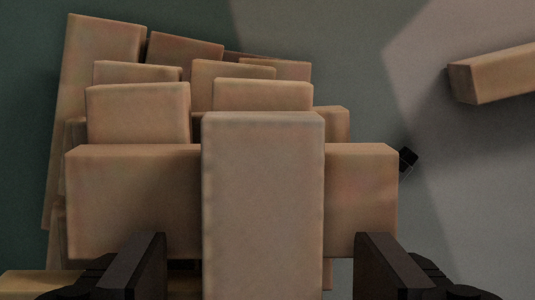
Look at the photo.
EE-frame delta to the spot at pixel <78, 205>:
left by 0.04 m, up by 0.02 m, forward by 0.01 m
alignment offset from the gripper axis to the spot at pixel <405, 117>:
right by 0.06 m, up by 0.02 m
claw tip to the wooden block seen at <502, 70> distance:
0.13 m
